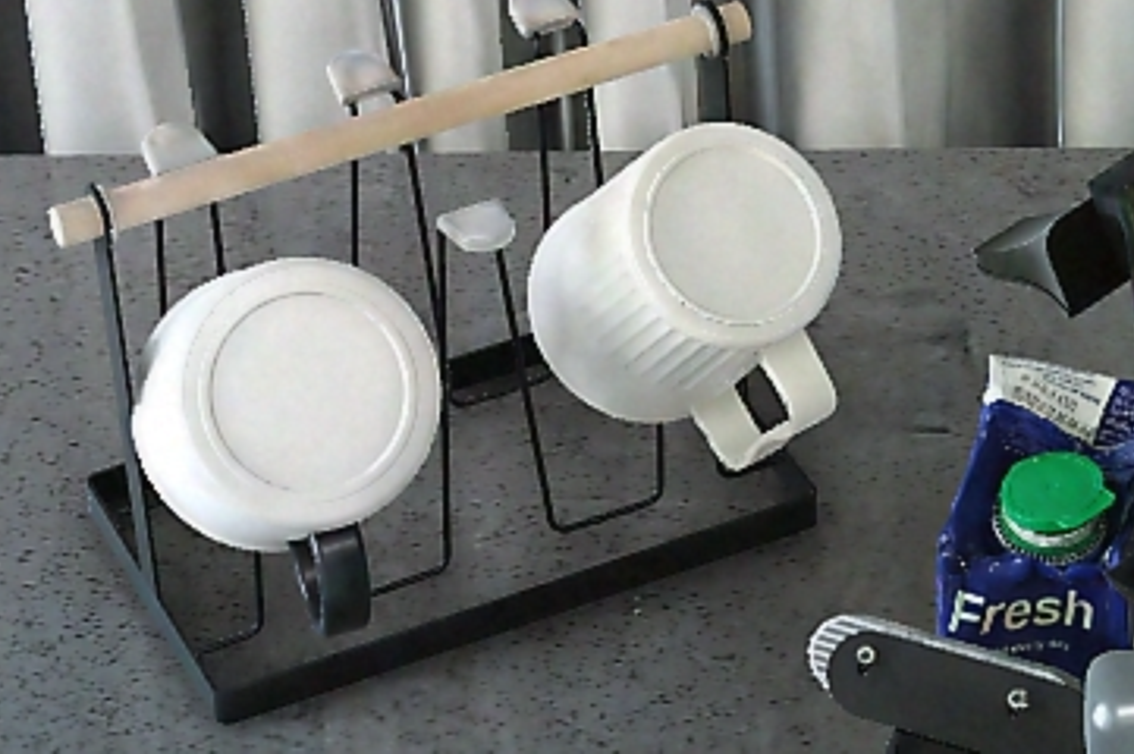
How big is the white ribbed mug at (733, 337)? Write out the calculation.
Actual span ~ 10.2 cm
Edges: (614, 179), (802, 429)
Span in pixels = sqrt((802 - 614)**2 + (429 - 179)**2) = 313 px
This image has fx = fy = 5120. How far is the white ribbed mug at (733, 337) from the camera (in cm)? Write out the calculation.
Depth = focal length * actual span / span in pixels = 5120 * 10.2 / 313 = 166.8 cm
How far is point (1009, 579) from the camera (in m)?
1.474
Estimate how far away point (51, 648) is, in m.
1.742
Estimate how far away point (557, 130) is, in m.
2.046
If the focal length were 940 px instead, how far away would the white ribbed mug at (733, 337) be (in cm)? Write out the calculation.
Depth = focal length * actual span / span in pixels = 940 * 10.2 / 313 = 30.6 cm
